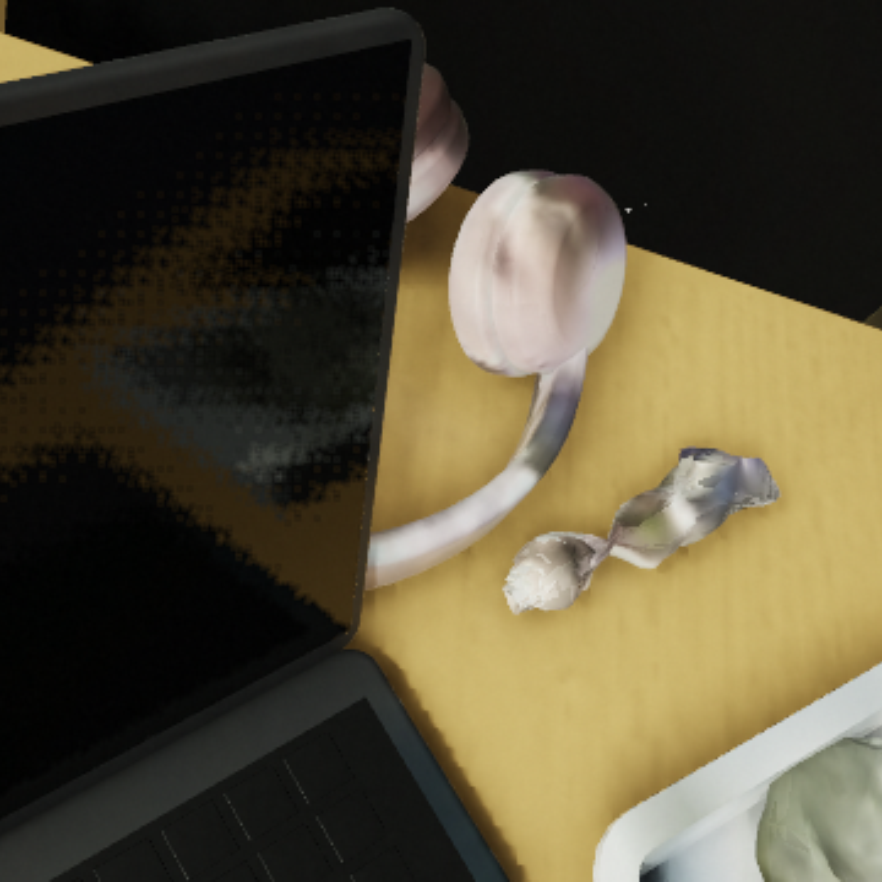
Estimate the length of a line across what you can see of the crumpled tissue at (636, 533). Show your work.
Physical span ≈ 2.6 cm
Opposite edges: (620, 505), (655, 567)
Apparent span = sqrt((655 - 620)^2 + (567 - 505)^2) = 71 px
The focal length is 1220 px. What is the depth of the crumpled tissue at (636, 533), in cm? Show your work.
Distance = focal length * physical span / apparent span = 1220 * 2.6 / 71 = 44.7 cm
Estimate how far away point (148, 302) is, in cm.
23.5
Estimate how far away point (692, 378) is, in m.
0.500
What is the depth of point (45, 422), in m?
0.236
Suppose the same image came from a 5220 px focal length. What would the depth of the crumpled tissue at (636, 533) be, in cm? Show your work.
Distance = focal length * physical span / apparent span = 5220 * 2.6 / 71 = 191.2 cm
